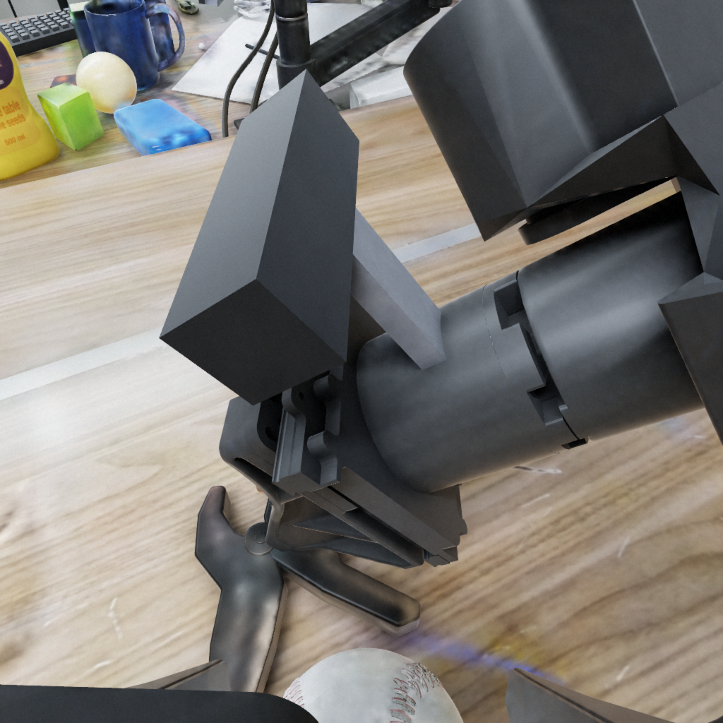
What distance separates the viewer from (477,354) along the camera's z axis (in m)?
0.15

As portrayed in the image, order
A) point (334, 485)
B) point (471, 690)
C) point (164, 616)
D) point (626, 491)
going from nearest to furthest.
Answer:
point (334, 485)
point (471, 690)
point (164, 616)
point (626, 491)

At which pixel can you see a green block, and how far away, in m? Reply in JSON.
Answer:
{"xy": [66, 121], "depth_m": 0.645}

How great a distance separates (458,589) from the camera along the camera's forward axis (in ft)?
0.87

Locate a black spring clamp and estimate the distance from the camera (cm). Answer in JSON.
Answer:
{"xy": [237, 630], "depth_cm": 23.8}

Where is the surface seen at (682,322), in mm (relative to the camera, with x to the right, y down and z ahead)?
(60, -7, 102)

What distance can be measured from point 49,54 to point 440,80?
3.320 feet

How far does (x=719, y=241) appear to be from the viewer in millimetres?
106

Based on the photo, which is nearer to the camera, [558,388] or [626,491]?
[558,388]

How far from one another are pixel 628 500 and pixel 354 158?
0.796 ft

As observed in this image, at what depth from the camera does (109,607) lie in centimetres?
26.1

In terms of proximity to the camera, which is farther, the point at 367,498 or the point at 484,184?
the point at 367,498

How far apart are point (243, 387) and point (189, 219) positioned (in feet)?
1.33

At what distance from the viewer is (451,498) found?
0.650 feet

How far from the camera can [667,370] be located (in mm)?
132

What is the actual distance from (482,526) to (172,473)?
17.4 centimetres

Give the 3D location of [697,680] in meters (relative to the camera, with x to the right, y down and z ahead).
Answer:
(0.147, 0.140, 0.238)

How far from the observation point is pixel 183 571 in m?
0.27

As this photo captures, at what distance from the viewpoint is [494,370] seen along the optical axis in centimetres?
14.8
